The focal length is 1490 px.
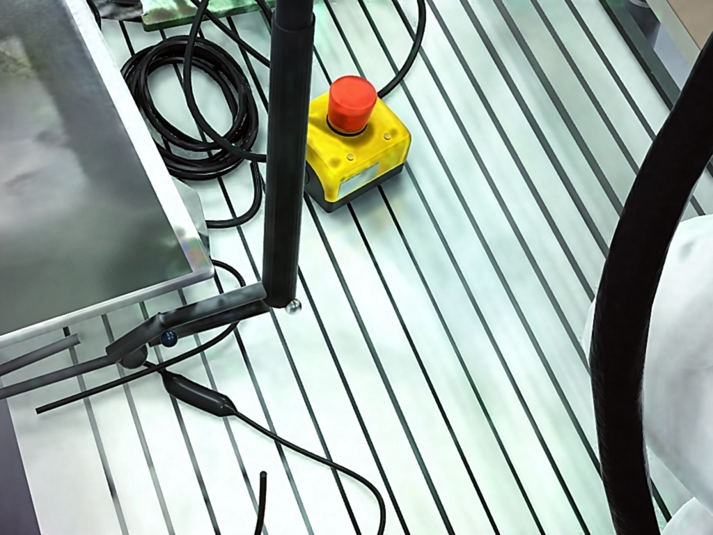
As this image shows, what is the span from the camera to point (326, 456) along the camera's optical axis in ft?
3.451

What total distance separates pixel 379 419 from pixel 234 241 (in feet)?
0.635

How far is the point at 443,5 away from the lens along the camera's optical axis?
1.332 metres

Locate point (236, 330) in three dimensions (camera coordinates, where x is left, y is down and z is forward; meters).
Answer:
(0.090, 0.047, 1.113)

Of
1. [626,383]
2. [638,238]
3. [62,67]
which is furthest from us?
[62,67]

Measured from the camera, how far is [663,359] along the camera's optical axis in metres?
0.636

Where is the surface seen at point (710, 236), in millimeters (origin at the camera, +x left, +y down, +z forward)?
(-151, -13, 636)

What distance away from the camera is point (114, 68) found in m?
1.180

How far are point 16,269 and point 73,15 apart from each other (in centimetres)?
25.7

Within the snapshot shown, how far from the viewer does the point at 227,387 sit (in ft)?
3.551

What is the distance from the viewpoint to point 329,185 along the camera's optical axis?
1.147 metres

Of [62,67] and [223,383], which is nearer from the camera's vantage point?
[223,383]

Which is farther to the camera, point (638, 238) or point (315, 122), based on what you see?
point (315, 122)

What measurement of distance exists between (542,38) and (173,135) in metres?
0.343

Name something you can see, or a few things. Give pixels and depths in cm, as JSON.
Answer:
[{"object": "emergency stop button", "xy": [377, 148], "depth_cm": 115.4}]

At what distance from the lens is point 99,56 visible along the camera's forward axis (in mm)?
1188

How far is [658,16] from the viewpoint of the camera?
3.826ft

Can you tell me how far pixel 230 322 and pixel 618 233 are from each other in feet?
1.780
